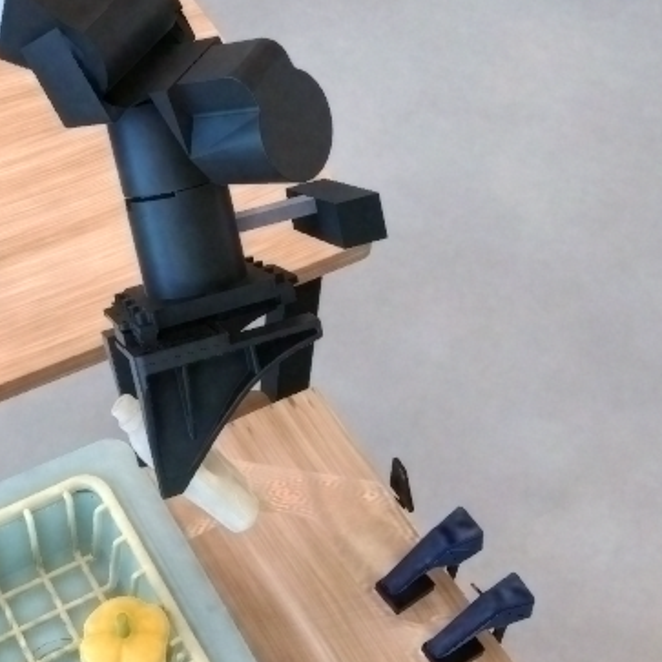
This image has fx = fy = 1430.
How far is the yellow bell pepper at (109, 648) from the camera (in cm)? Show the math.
True size ≈ 4.7 cm
Edge pixels: (80, 646), (165, 652)
Apparent size = √((165 − 80)² + (652 − 646)²) = 85 px
Depth = focal length × true size ÷ apparent size = 1430 × 4.7 ÷ 85 = 79.1 cm
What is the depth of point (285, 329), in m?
0.740
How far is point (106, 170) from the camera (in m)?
1.196
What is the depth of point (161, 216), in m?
0.744
